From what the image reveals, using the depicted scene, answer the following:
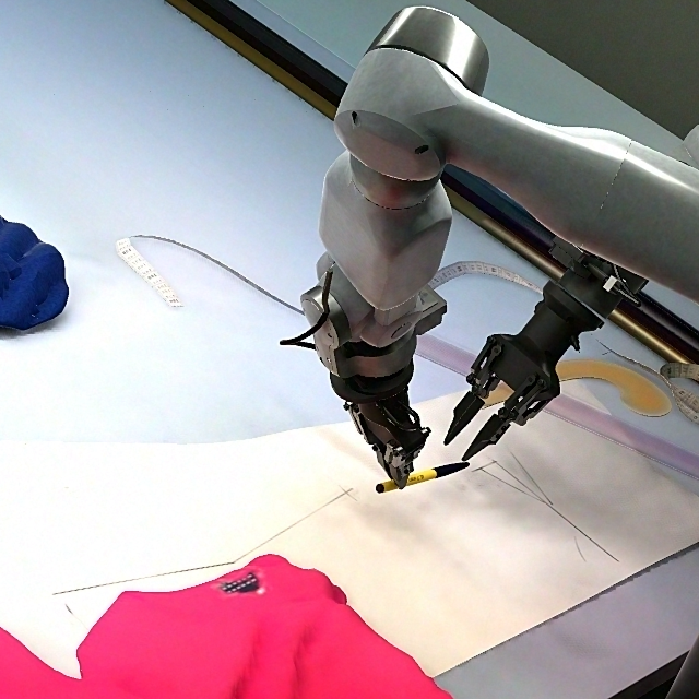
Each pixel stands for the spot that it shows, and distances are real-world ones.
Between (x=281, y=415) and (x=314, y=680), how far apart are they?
419mm

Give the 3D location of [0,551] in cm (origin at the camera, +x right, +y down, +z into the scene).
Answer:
(-31.4, 18.2, 185.4)

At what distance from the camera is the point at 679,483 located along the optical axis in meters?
2.299

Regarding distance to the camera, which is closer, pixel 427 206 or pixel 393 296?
pixel 427 206

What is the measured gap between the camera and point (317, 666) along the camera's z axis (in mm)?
1838

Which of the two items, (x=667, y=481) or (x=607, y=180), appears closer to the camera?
(x=607, y=180)

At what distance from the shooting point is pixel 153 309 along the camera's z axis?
2.274 meters

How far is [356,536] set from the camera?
6.667ft

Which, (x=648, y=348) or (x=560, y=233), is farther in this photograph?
(x=648, y=348)

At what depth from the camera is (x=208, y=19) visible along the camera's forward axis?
292.9 centimetres

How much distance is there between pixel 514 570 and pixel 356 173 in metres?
0.609

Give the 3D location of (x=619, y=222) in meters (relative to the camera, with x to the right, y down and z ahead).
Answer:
(0.194, -0.091, 1.474)

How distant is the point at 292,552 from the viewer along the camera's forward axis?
1.981 meters

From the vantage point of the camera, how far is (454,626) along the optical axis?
6.430 feet

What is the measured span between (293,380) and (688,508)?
1.492 feet

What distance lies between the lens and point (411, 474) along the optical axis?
208.7 cm

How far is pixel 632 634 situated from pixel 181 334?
59.0cm
